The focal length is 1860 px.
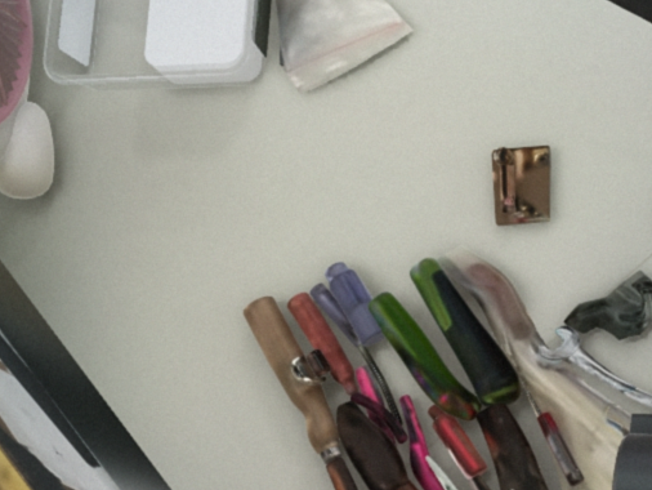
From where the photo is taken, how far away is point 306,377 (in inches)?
49.54

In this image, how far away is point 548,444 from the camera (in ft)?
3.963

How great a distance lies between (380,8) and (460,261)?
0.203 meters

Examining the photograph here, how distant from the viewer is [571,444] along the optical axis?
3.968 ft

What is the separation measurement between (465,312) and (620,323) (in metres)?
0.102

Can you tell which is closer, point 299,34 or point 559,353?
point 559,353

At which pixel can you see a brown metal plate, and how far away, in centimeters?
[522,197], 126.4 centimeters

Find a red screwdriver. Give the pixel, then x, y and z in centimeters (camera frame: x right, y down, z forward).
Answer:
[331, 351], at (0.4, 7.2, 126.7)

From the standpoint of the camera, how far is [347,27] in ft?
4.382

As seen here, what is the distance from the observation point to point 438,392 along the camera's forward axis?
1.230m

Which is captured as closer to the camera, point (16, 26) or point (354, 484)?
point (354, 484)

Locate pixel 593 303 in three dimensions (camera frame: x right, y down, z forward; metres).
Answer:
(0.176, 0.039, 1.226)

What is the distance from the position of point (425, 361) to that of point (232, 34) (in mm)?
277

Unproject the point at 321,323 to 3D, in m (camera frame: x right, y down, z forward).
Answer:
(-0.003, 0.053, 1.277)

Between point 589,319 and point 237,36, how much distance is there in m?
0.323

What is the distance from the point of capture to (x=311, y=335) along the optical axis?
1.275m

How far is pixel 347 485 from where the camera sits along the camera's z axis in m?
1.244

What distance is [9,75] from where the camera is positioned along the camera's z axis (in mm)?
1371

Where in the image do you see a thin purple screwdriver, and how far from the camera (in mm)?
[339, 320], 1280 mm
